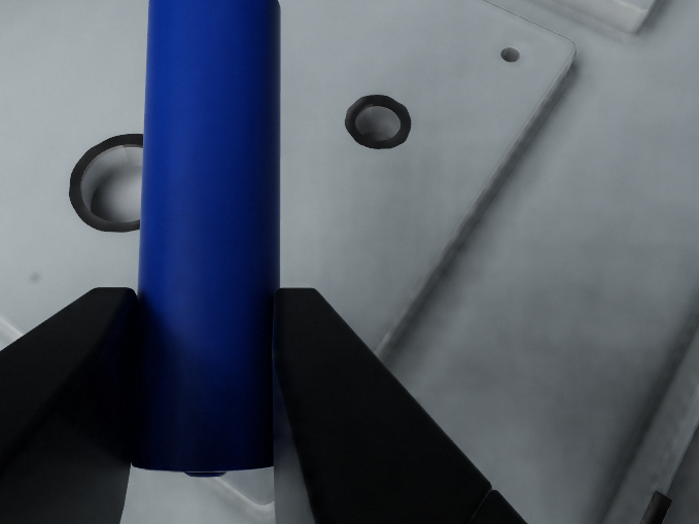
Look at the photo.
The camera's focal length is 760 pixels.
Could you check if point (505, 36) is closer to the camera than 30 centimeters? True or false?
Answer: True.
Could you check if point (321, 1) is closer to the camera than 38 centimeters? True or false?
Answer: True.
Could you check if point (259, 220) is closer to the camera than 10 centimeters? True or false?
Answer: True.
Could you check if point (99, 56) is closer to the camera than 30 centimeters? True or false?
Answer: True.
